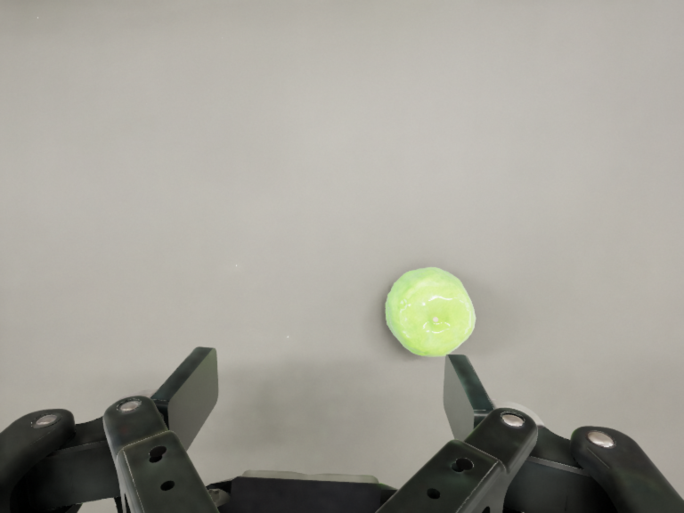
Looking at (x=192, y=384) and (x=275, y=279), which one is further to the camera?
(x=275, y=279)

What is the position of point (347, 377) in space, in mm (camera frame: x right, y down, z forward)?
(6, 118, 386)

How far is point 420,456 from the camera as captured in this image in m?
0.386

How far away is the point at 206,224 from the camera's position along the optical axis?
38.6cm

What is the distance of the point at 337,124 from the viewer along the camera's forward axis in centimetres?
37.7

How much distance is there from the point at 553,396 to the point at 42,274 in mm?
514

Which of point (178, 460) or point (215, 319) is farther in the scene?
point (215, 319)

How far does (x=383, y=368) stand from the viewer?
384mm

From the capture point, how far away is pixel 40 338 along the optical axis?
1.302 feet

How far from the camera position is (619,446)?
9.0cm

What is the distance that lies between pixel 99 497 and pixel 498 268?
35.0cm

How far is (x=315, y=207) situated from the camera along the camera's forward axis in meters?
0.381

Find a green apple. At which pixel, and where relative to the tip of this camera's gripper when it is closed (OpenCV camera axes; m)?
(421,307), offset (0.066, -0.003, 0.151)

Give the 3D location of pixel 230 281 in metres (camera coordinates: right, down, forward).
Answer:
(-0.109, 0.025, 0.387)

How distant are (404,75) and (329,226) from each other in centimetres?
15.9

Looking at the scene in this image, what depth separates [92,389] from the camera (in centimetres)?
39.7

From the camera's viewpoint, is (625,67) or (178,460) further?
(625,67)

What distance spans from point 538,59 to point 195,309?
40.3cm
